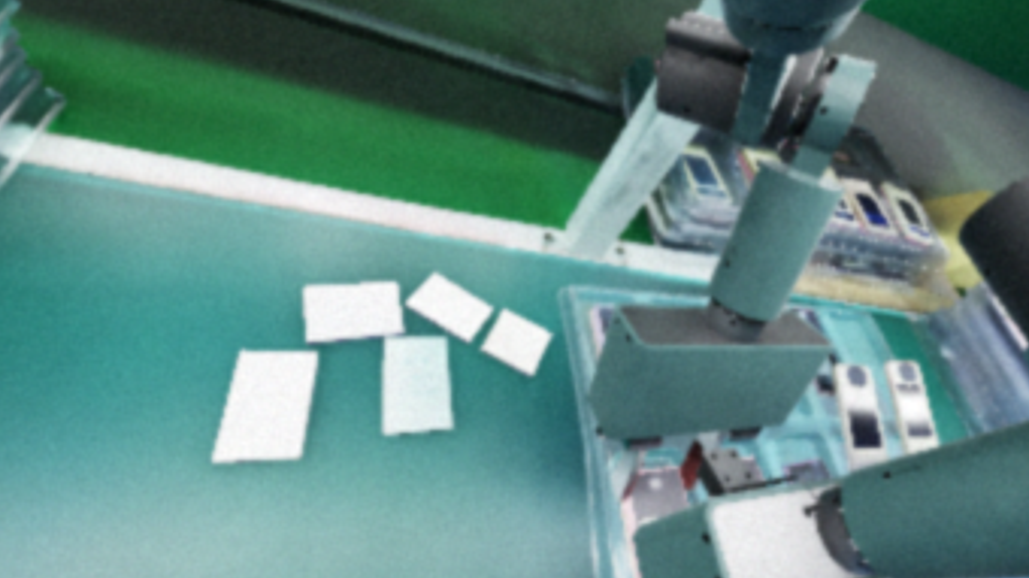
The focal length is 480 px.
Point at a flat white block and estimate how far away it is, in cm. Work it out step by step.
Pixel: (270, 403)
Opposite edges: (256, 459), (274, 351)
Size in pixels = √((274 − 256)² + (459 − 351)²) = 109 px
True size ≈ 7.3 cm
Distance = focal length × true size / size in pixels = 480 × 7.3 / 109 = 32.1 cm
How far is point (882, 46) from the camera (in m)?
1.539
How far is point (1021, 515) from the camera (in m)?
0.151
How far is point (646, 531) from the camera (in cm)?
24.8
